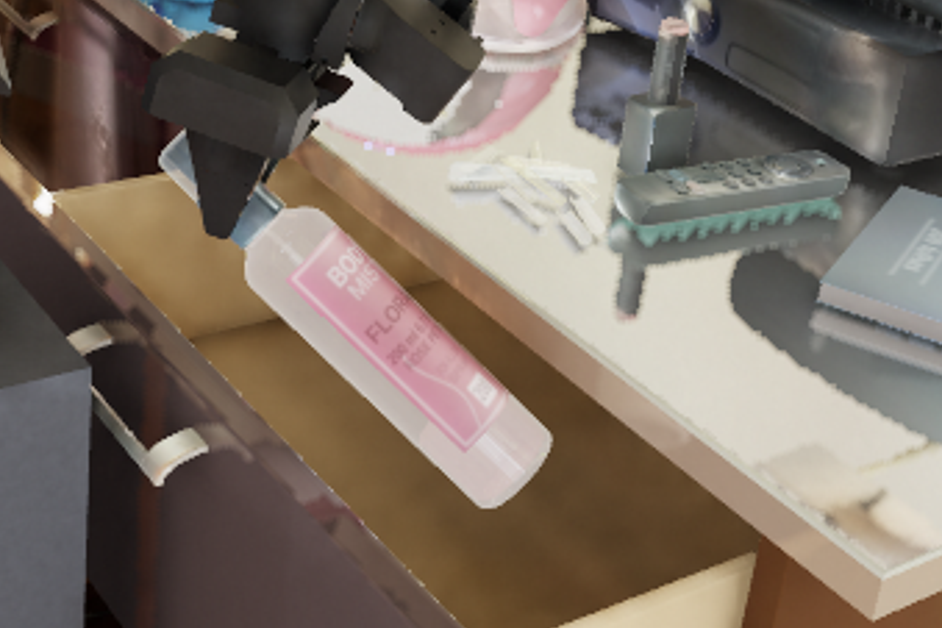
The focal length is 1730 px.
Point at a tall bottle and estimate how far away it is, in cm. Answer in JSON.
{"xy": [432, 398], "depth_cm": 76.5}
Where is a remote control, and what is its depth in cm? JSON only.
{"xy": [743, 176], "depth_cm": 94.6}
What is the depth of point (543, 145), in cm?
100.5
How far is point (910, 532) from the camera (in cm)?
69.2
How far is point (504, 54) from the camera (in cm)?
113.5
